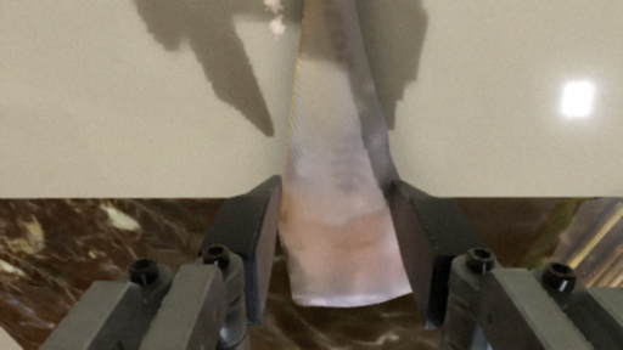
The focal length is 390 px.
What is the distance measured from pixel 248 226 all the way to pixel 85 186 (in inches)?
5.89

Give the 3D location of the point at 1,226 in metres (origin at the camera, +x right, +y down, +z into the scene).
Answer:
(-0.194, 0.032, 0.242)

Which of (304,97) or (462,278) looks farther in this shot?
(304,97)

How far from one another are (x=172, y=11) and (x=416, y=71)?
3.44 inches

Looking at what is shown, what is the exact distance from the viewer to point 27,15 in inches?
5.93

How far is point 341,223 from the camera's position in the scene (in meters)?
0.141

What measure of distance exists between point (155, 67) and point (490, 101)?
0.406 ft

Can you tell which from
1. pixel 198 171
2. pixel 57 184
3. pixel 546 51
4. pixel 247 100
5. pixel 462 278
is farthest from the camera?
pixel 57 184

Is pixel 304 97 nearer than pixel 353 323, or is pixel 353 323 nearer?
pixel 304 97

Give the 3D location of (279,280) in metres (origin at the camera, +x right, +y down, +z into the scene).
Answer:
(-0.017, 0.057, 0.208)

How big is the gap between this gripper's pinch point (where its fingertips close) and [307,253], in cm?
3.4

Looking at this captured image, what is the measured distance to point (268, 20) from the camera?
5.12 inches

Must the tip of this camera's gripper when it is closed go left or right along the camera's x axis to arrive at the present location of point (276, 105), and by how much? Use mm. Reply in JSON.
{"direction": "left", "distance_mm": 21}

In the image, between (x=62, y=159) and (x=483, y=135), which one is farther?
(x=62, y=159)

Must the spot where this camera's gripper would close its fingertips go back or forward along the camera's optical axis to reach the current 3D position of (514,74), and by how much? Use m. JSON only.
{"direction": "back", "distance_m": 0.019}

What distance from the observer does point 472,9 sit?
11.4 centimetres

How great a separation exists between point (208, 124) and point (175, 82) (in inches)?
0.81

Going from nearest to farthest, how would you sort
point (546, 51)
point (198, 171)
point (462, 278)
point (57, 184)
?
1. point (462, 278)
2. point (546, 51)
3. point (198, 171)
4. point (57, 184)

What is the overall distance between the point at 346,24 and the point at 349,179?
0.049m

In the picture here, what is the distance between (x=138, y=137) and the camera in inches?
6.83

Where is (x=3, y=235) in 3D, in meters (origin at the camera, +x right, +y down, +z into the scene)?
(-0.197, 0.039, 0.248)

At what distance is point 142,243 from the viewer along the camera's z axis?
21.8cm

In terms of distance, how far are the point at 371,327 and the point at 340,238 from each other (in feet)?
0.308

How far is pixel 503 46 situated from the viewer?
0.387ft

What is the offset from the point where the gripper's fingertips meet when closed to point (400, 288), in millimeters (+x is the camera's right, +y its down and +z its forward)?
(27, 41, 9)

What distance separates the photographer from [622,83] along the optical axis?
0.116 meters

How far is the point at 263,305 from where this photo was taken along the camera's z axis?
0.307 ft
